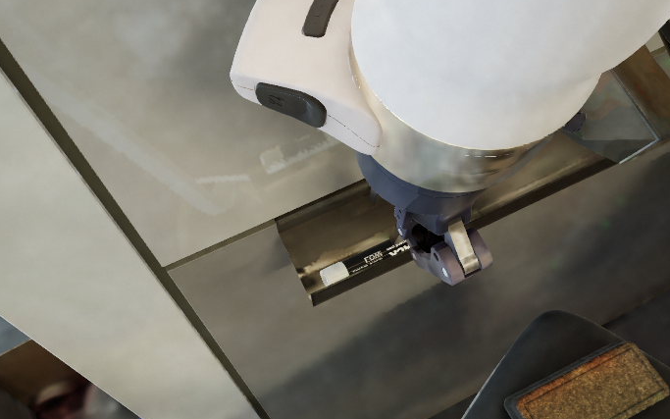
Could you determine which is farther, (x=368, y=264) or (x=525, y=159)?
(x=368, y=264)

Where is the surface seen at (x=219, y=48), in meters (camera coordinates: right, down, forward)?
(-0.064, -0.089, 0.323)

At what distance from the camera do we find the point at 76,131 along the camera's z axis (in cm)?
32.2

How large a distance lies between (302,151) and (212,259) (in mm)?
121

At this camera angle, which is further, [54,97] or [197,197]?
[197,197]

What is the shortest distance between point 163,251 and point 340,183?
0.146 meters

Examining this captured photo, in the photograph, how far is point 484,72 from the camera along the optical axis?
0.147 m

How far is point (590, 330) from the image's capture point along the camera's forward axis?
54.9 cm

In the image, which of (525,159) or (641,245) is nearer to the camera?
(525,159)

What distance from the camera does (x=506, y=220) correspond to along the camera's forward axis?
0.658 meters

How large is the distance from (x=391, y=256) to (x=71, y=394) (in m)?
1.183

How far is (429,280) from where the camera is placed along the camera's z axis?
27.09 inches

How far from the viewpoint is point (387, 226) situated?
469 mm

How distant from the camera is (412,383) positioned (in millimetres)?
984

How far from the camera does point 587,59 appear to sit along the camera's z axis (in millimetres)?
139

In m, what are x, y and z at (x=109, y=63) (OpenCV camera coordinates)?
(-0.116, -0.075, 0.301)

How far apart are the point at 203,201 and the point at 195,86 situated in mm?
101
